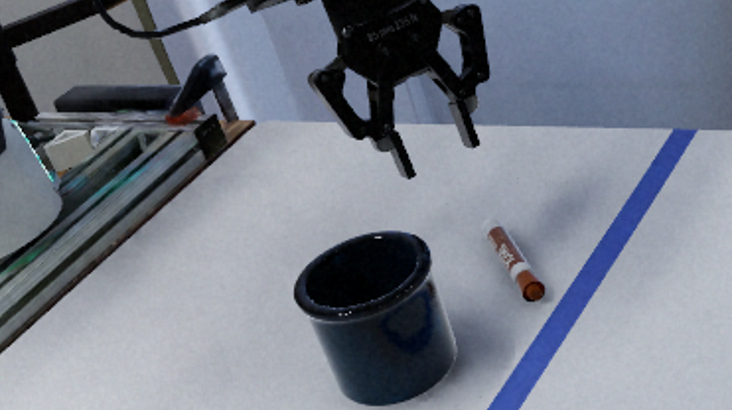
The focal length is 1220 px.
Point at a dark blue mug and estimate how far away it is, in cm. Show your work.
Pixel: (383, 318)
Edge pixels: (344, 240), (421, 394)
Size in the image = sqrt((421 - 344)**2 + (394 - 240)**2) = 172 px
Actual size ~ 13.1 cm
Depth = focal length * actual size / size in the image = 1220 * 13.1 / 172 = 92.9 cm
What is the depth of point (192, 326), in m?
1.06
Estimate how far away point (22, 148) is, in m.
1.18
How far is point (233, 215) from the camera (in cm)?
121.1
